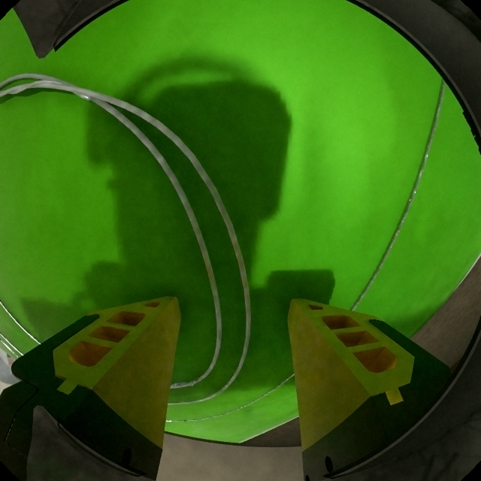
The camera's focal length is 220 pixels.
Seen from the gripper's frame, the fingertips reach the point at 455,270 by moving 14 centimeters right, 1 centimeter up and 1 centimeter forward.
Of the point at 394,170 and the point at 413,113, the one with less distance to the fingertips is the point at 394,170.
